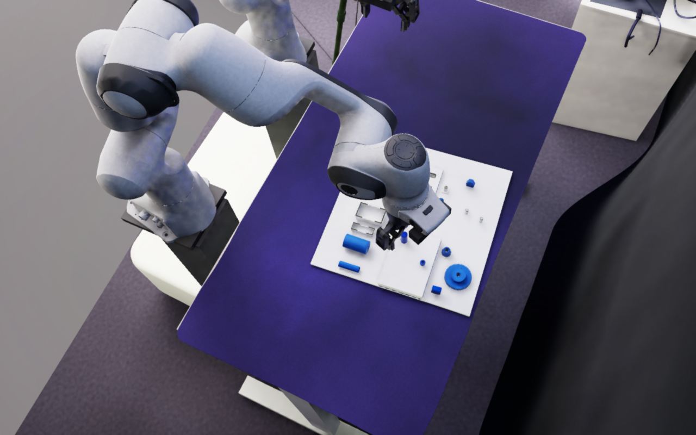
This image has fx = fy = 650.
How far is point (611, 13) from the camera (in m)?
2.04
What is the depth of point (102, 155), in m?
1.24
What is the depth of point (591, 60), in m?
2.25
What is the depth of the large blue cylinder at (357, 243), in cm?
146.2
